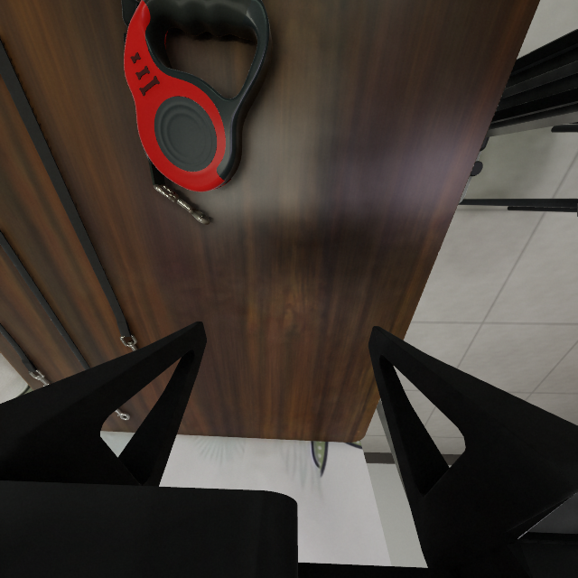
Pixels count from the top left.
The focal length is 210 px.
The camera depth at the red retractable leash located at (186, 130) is 15.7 cm.
distance from the surface at (1, 169) to the red retractable leash located at (186, 130) is roughly 20.3 cm
The surface at (255, 85) lies at roughly 15.1 cm from the camera.
Measured from the camera, the surface at (244, 399) is 37.0 cm away.
